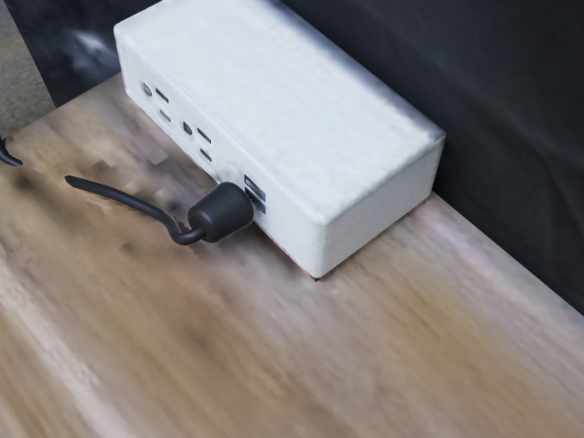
Q: For this photo, is the spot at <162, 29> or the spot at <192, 416> closer to the camera?
A: spot at <192, 416>
Q: For this photo, is the spot at <62, 415> or the spot at <446, 219> closer to the camera?
A: spot at <62, 415>
Q: What is the true 3D distance from the black power plug located at <229, 198> to the white power strip box located at <243, 70>? I need it in millimetres. Digits only.
A: 59
Q: If I drew a straight line from the spot at <62, 415> to the spot at <325, 88>, how long would it be? I need it in millimetres. Digits only.
A: 167
Q: Report the depth value at the white power strip box located at <243, 70>. I need it in millimetres. Digits only.
A: 346
Q: the depth at the black power plug located at <229, 198>? I need it in millimetres. Digits only.
A: 324
